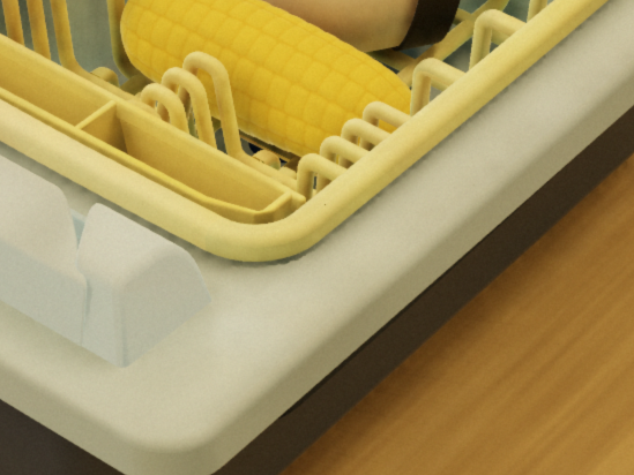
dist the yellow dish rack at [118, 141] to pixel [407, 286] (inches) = 3.3
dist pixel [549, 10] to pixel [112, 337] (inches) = 6.1
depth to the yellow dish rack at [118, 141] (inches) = 28.3
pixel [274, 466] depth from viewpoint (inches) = 28.8
